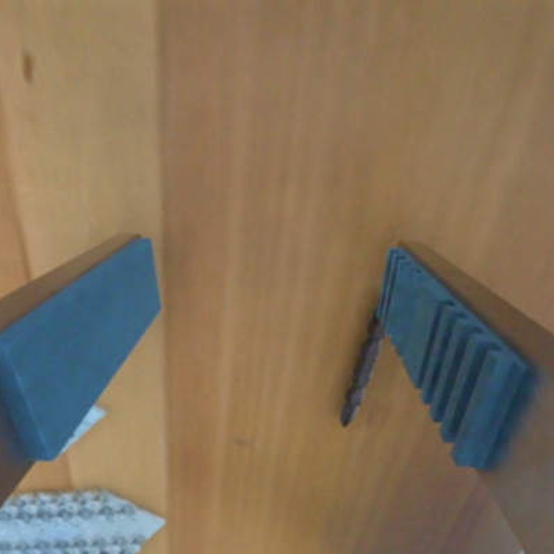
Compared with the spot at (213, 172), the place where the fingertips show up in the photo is lower.
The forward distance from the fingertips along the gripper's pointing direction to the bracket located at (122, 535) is 0.6 inches.
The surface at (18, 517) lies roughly 7.4 inches from the fingertips.
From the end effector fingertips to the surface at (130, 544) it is 6.7 inches.
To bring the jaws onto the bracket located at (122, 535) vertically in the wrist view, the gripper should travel 6.0 inches down.
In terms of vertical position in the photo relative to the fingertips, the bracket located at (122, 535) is further down.
